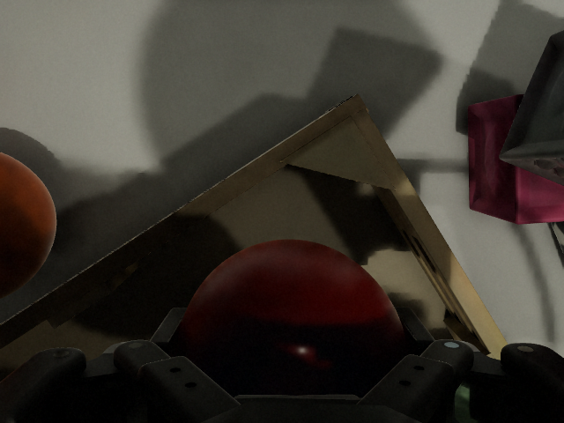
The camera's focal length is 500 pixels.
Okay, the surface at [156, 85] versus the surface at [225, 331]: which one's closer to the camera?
the surface at [225, 331]
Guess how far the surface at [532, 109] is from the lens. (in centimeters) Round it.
20 centimetres
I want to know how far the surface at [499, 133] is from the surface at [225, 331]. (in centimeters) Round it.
16 centimetres
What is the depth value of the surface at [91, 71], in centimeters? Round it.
26 centimetres
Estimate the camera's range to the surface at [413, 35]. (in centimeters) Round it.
25 centimetres
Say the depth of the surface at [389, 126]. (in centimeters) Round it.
26 centimetres
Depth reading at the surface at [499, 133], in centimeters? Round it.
23 centimetres
